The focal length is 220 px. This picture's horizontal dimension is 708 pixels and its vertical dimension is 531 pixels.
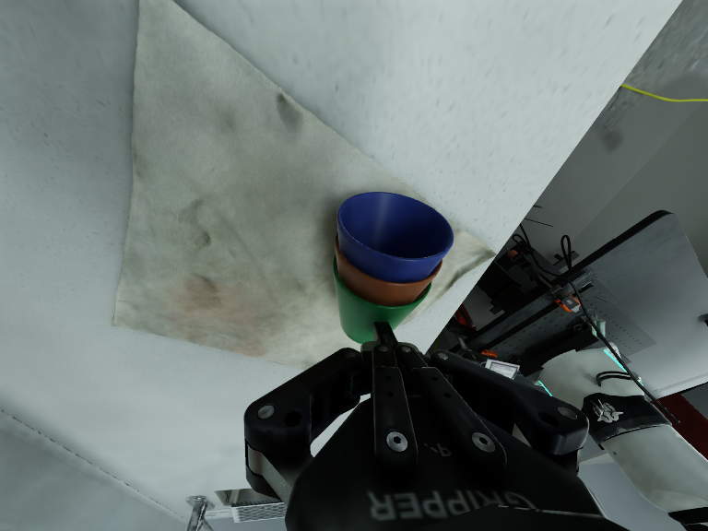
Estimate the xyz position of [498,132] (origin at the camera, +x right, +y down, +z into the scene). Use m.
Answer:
(0.106, -0.098, 0.161)

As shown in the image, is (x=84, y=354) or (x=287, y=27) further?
(x=84, y=354)

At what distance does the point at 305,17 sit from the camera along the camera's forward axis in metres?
0.119

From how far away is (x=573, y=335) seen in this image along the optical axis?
53.7 centimetres

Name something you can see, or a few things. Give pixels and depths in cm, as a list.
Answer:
- blue cup [400, 239]: 19.1 cm

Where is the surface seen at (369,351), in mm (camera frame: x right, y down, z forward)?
(9, 50, 127)

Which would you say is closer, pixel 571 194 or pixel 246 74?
pixel 246 74

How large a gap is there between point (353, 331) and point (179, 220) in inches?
6.63

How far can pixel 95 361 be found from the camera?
10.95 inches

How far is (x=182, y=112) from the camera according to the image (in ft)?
0.433

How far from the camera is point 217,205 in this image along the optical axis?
16.6 centimetres

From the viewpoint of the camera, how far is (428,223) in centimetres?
16.8

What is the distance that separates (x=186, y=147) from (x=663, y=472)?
2.441 feet

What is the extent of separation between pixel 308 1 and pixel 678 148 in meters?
1.911

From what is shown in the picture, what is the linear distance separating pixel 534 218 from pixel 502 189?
1382mm

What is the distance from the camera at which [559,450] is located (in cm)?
7.4

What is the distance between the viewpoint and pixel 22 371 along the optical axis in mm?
276

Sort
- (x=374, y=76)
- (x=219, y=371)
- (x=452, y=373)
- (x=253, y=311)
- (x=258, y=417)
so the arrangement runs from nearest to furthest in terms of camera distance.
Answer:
1. (x=258, y=417)
2. (x=452, y=373)
3. (x=374, y=76)
4. (x=253, y=311)
5. (x=219, y=371)
